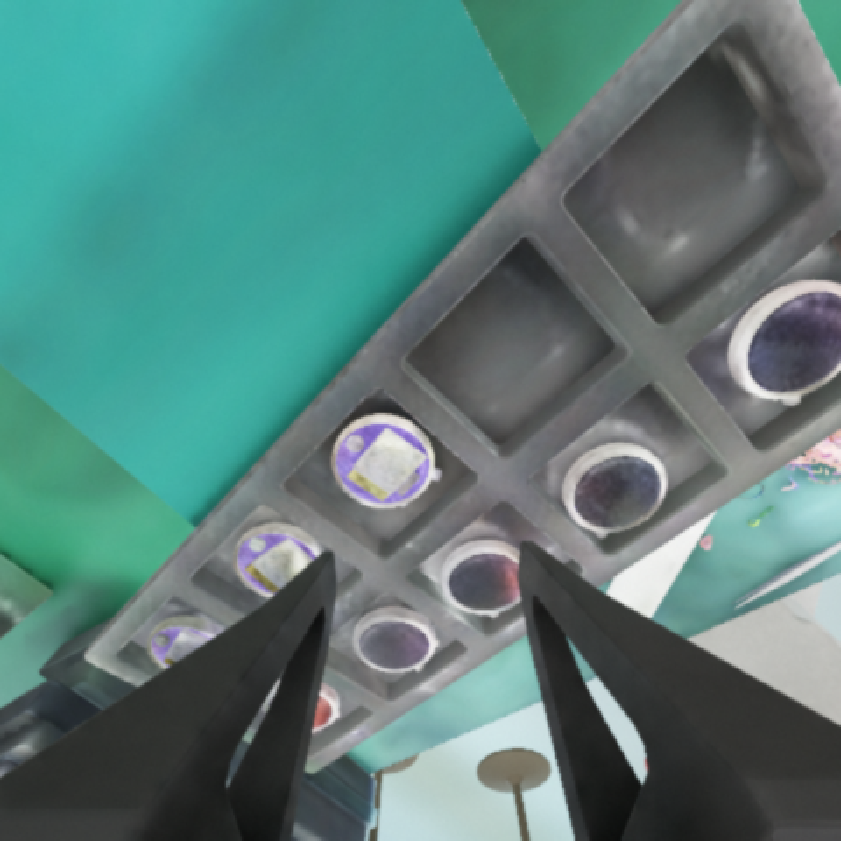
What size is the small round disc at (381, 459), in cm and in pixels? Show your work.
Real span ≈ 4.6 cm
Opposite edges: (352, 422), (413, 499)
Span in pixels = √((413 - 352)² + (499 - 422)²) = 98 px
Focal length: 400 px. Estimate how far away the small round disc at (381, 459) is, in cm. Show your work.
Depth = focal length × real span / span in pixels = 400 × 4.6 / 98 = 18.8 cm
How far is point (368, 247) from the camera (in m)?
0.160
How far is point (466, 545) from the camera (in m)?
0.198
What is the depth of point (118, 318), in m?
0.171
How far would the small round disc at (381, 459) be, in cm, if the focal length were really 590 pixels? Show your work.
Depth = focal length × real span / span in pixels = 590 × 4.6 / 98 = 27.7 cm
